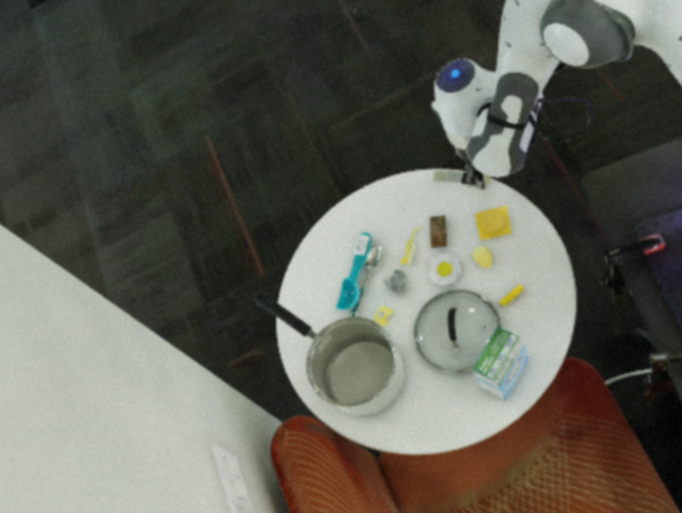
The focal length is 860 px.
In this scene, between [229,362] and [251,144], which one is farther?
[251,144]

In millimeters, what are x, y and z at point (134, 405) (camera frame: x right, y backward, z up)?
(-306, -1263, -220)

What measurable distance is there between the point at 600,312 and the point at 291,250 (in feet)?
3.097

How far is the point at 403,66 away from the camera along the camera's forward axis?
9.479 ft

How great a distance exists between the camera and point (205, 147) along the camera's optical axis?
9.819 ft

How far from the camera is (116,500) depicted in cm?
106.4

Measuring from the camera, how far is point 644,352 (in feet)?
7.505

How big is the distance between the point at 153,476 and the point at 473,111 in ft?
2.655

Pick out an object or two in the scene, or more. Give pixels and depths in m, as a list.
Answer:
- blue green box (504, 349): 1.524 m
- teal utensil (348, 304): 1.777 m
- steel pot (355, 351): 1.730 m
- glass pot lid (439, 342): 1.664 m

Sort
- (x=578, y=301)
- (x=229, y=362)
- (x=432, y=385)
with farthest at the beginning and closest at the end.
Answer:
(x=229, y=362) → (x=578, y=301) → (x=432, y=385)

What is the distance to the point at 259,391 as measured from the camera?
100.55 inches

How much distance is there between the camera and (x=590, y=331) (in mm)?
2350

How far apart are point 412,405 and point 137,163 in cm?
175.5

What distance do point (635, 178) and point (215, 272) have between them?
4.942 feet

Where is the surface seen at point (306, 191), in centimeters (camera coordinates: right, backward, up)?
(-11.2, -279.6, 20.9)

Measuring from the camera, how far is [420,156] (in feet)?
8.949

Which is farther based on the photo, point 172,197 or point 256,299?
point 172,197

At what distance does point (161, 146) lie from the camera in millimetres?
3054
